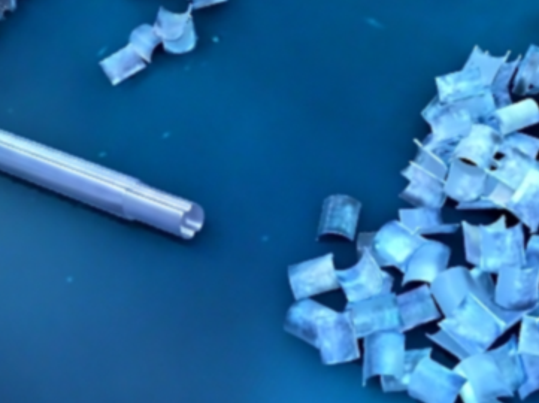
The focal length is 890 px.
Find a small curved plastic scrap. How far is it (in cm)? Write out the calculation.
Position in the image: (457, 85)
Endpoints: (439, 91), (482, 81)
Apparent size = √((482 − 439)² + (91 − 81)²) = 44 px
Actual size ≈ 1.2 cm
Distance = focal length × actual size / apparent size = 890 × 1.2 / 44 = 24.3 cm
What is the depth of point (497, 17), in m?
0.278
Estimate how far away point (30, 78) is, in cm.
31.3
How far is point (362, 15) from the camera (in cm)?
29.2
